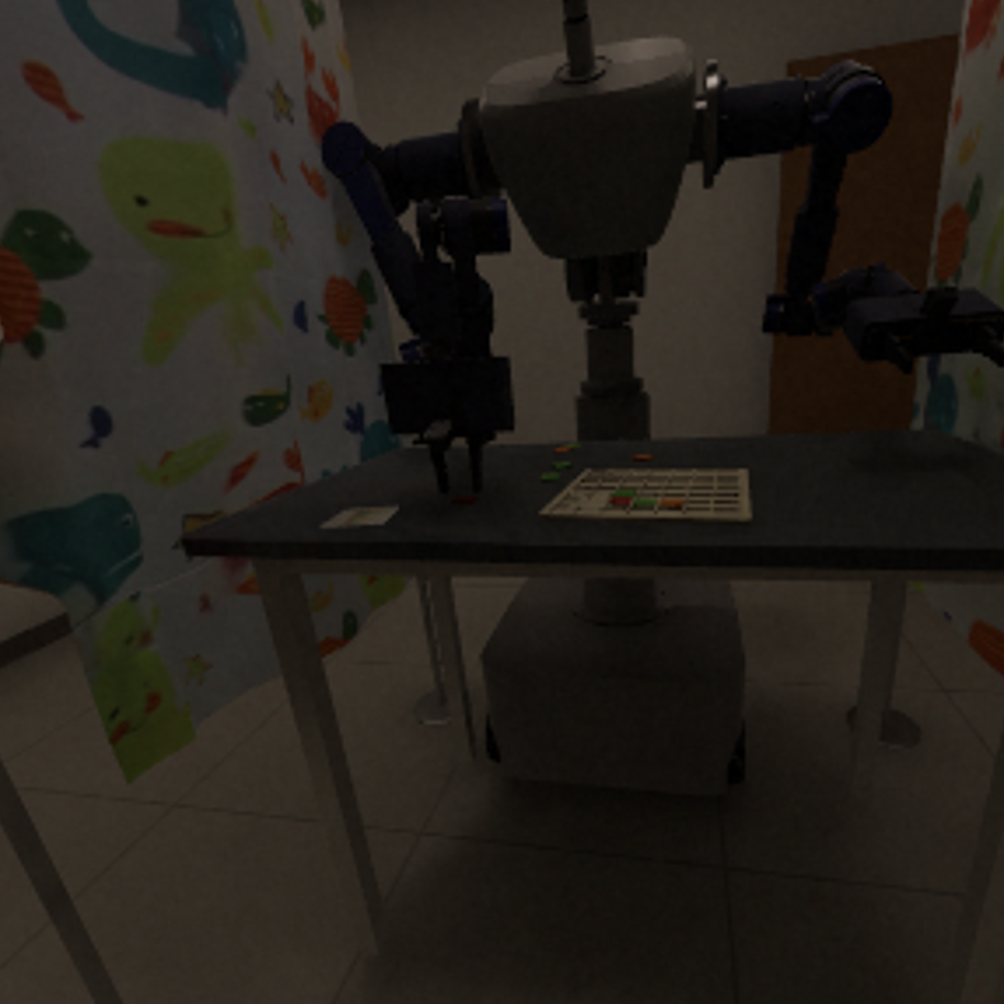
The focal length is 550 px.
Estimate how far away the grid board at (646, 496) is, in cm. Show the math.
Real span ≈ 22.5 cm
Endpoints: (559, 496), (747, 496)
Span in the image = 747 − 559 = 188 px
Distance = focal length × real span ÷ span in the image = 550 × 22.5 ÷ 188 = 65.8 cm
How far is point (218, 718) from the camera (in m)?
1.544
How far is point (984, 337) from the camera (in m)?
0.614
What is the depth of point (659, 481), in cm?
71.8
